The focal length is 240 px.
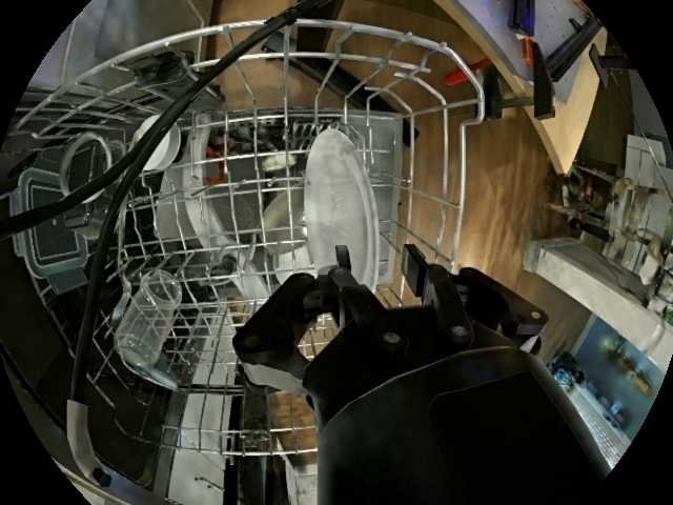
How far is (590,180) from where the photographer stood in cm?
93.5

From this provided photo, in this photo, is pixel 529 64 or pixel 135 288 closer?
pixel 529 64

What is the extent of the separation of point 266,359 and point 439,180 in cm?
107.8

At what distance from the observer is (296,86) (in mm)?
733

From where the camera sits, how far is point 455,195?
101.6 centimetres

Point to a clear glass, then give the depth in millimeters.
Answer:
[135, 331], 194 millimeters

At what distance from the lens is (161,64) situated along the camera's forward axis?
0.373 ft

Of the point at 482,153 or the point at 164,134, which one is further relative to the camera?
the point at 482,153

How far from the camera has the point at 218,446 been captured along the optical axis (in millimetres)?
486

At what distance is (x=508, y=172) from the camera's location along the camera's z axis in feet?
3.341

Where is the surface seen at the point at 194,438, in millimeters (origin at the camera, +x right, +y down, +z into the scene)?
(-331, 432, 376)

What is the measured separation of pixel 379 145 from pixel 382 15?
0.650 meters

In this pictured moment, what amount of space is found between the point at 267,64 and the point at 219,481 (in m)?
1.349

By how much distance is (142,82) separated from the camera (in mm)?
114

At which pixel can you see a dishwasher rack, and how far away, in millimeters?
(235, 263), 356 millimeters

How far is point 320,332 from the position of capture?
1178 mm

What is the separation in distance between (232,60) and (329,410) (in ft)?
0.397

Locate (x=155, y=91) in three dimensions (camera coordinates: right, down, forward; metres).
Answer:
(-0.161, -0.143, 0.137)

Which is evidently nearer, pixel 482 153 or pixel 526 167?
pixel 482 153
